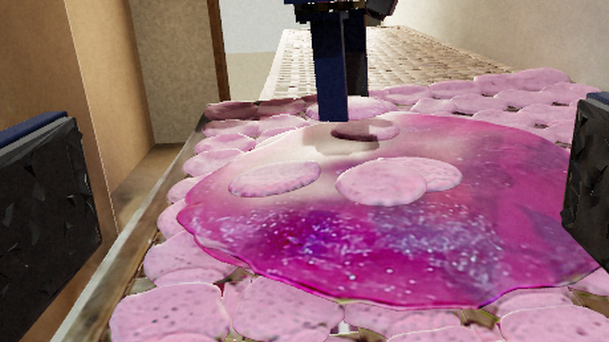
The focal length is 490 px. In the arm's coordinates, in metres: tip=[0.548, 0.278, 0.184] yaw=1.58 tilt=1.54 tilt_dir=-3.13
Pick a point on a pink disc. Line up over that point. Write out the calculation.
Pink disc: at (361, 104)
Spot straight below the gripper: below the picture
Gap right in the picture ≈ 0.030 m
Gap up in the picture ≈ 0.354 m
Picture right, in the arm's axes = (cos(yaw), sin(yaw)) = (cos(1.58), sin(1.58)) = (-0.009, 1.000)
Picture up, in the arm's axes = (-sin(yaw), cos(yaw)) = (-1.000, -0.009)
Move = gap right × picture right + gap up × picture up = 0.030 × (-0.009, 1.000) + 0.354 × (-1.000, -0.009) = (-0.354, 0.027) m
Goal = tip + move = (0.548, 0.278) + (-0.354, 0.027) = (0.194, 0.305) m
Distance to move = √((-0.354)² + 0.027²) = 0.355 m
Lined up before moving (within 0.02 m)? 0.355 ≥ 0.02, so no
